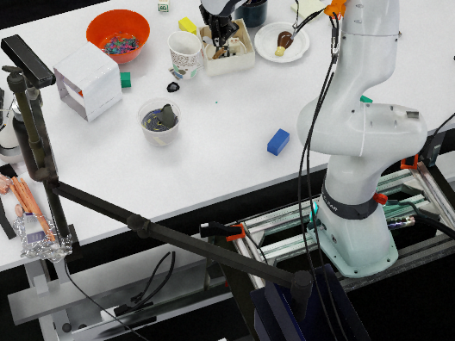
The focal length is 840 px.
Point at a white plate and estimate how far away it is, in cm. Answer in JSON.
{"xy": [269, 32], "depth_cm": 235.2}
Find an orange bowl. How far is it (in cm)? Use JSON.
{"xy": [130, 21], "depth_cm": 235.9}
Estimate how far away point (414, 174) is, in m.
2.027
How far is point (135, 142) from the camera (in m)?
2.153
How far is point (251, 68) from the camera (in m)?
2.283
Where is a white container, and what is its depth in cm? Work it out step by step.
Pixel: (96, 82)
Opposite edges: (69, 54), (108, 108)
Apparent size = √((108 - 69)² + (108 - 54)²) = 67 px
Physical size ≈ 17.4 cm
Depth = focal length × physical size / apparent size = 840 × 17.4 / 67 = 218.1 cm
